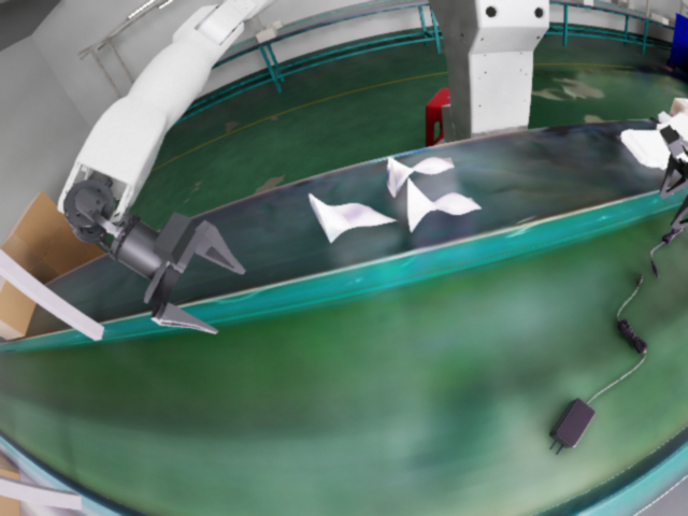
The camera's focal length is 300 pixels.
Q1. the depth at the cord at <635, 340>? Give it in mm. Say it as you would aloud.
A1. Two hundred ninety millimetres

Q2. Distance of pixel <425, 258> from the lens? Give it in mm. Say it as you would aloud.
A2. Four hundred ninety-one millimetres

Q3. The white curled sheet at <430, 165> — depth? Give it in mm. Say it as you would aloud.
A3. Five hundred forty-one millimetres

